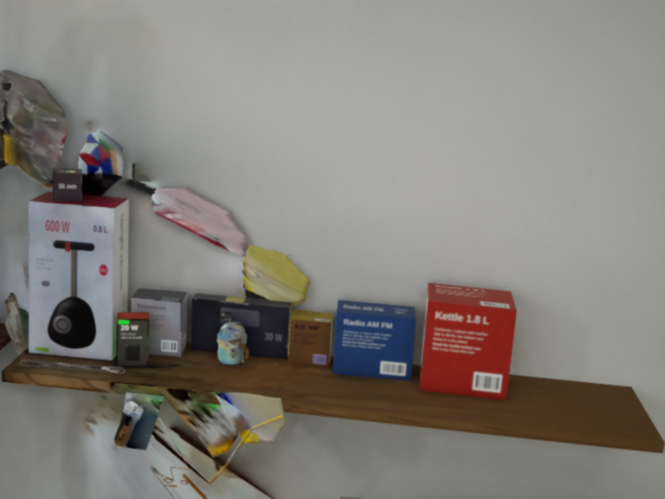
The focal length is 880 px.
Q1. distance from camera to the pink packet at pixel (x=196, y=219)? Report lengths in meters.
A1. 2.03 m.

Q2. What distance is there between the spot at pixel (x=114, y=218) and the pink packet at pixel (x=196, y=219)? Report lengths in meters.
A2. 0.19 m.

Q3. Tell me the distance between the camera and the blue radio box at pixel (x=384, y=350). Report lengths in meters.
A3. 1.98 m.

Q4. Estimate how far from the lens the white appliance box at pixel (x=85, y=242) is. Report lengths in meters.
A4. 1.93 m.

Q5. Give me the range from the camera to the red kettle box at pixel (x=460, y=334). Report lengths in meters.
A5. 1.91 m.

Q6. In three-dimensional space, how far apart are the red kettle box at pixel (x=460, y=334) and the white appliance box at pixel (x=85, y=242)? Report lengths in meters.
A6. 0.84 m.

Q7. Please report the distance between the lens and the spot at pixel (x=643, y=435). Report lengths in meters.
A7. 1.83 m.

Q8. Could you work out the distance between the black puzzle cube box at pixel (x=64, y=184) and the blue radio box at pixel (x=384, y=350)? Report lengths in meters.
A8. 0.80 m.

